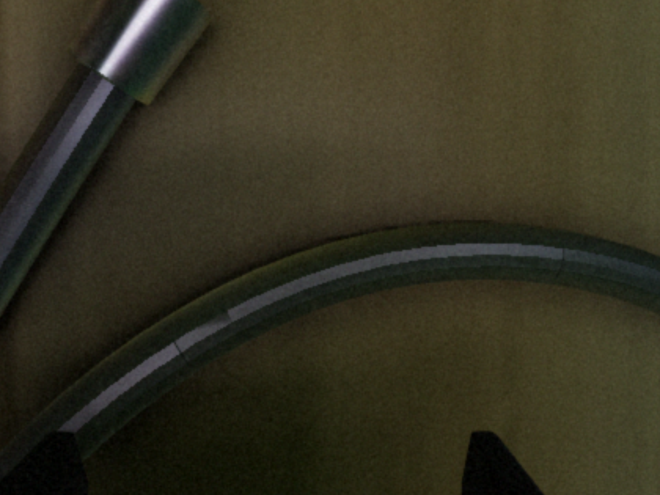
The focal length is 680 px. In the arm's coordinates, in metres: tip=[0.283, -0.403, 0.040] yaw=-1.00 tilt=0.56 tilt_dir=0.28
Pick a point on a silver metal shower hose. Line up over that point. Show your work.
Silver metal shower hose: at (308, 286)
Spot straight below the gripper: (238, 334)
Error right in the image ≈ 0.016 m
Error up in the image ≈ 0.015 m
Image right, in the arm's axes = (cos(yaw), sin(yaw)) = (cos(-1.00), sin(-1.00)) = (0.540, -0.841)
Image up, in the arm's axes = (-sin(yaw), cos(yaw)) = (0.841, 0.540)
Move = error right · image right + error up · image up = 0.016 · (0.540, -0.841) + 0.015 · (0.841, 0.540) = (0.021, -0.005) m
Goal = tip + move = (0.283, -0.403) + (0.021, -0.005) = (0.304, -0.408) m
Distance to move = √(0.021² + (-0.005)²) = 0.022 m
Lined up before the move (within 0.02 m)? 0.022 ≥ 0.02, so no
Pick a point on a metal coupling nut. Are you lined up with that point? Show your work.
Metal coupling nut: at (156, 41)
Spot straight below the gripper: (238, 334)
Error right in the image ≈ -0.020 m
Error up in the image ≈ 0.070 m
Image right, in the arm's axes = (cos(yaw), sin(yaw)) = (cos(-1.00), sin(-1.00)) = (0.540, -0.841)
Image up, in the arm's axes = (-sin(yaw), cos(yaw)) = (0.841, 0.540)
Move = error right · image right + error up · image up = -0.020 · (0.540, -0.841) + 0.070 · (0.841, 0.540) = (0.048, 0.055) m
Goal = tip + move = (0.283, -0.403) + (0.048, 0.055) = (0.331, -0.348) m
Distance to move = √(0.048² + 0.055²) = 0.073 m
Lined up (within 0.02 m)? 0.073 ≥ 0.02, so no
